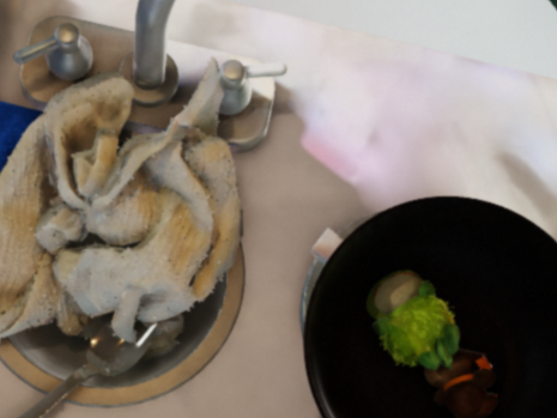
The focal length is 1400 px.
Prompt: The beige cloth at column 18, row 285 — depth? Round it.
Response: about 84 cm

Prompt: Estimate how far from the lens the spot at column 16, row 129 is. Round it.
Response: about 86 cm

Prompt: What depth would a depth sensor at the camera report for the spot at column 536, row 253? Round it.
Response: about 81 cm

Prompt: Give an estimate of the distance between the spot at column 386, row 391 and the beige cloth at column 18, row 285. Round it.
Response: about 23 cm

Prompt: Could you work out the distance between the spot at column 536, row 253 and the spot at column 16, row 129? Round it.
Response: about 32 cm

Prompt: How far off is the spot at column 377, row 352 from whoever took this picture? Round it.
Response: about 83 cm

